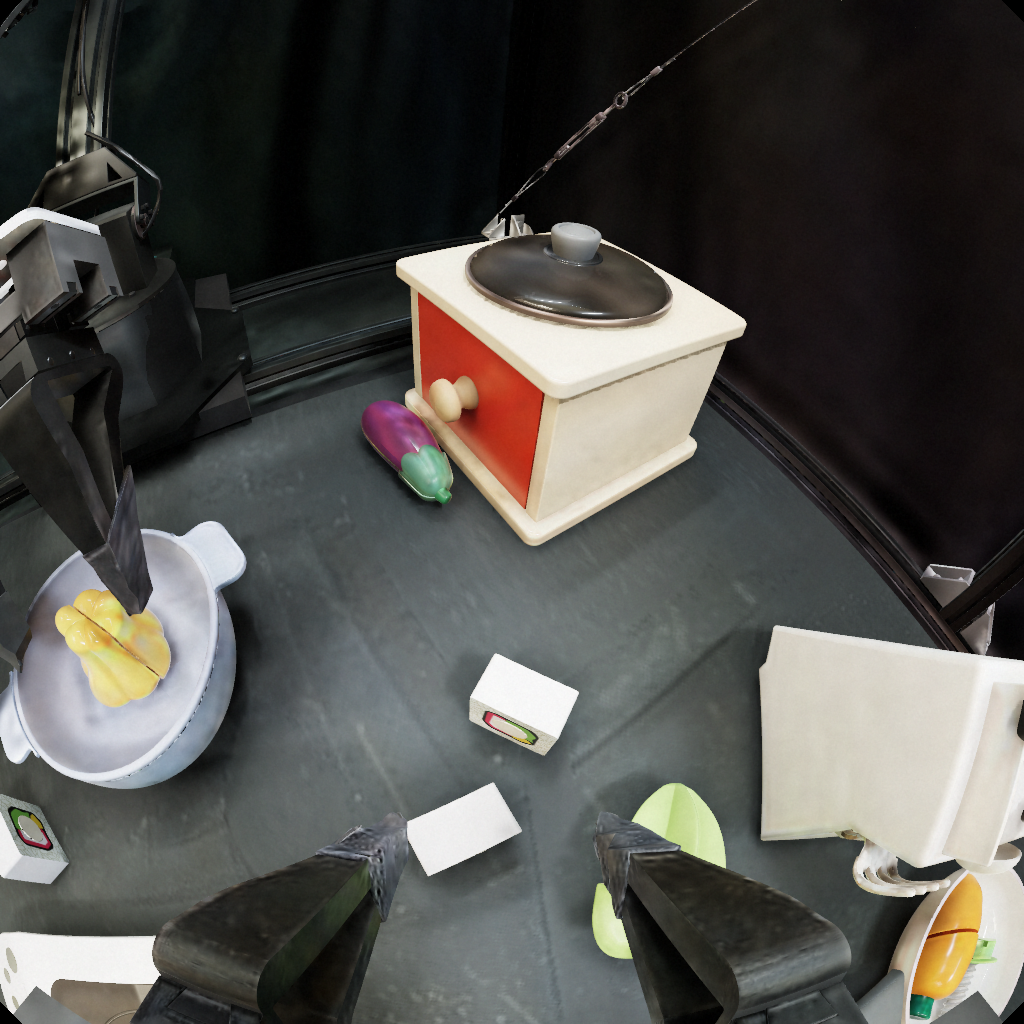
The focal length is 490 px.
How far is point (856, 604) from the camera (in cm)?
25.9
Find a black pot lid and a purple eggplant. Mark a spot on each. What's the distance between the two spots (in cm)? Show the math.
Black pot lid: at (559, 279), depth ≈ 21.9 cm
Purple eggplant: at (436, 479), depth ≈ 26.2 cm
Offset in the image plane ≈ 11.5 cm
Depth offset = 26.2 - 21.9 = 4.3 cm
Straight-line distance = √(offset in the image plane² + depth offset²) = √(11.5² + 4.3²) = 12.3 cm
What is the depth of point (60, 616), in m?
0.141
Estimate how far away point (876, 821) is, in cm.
10.5
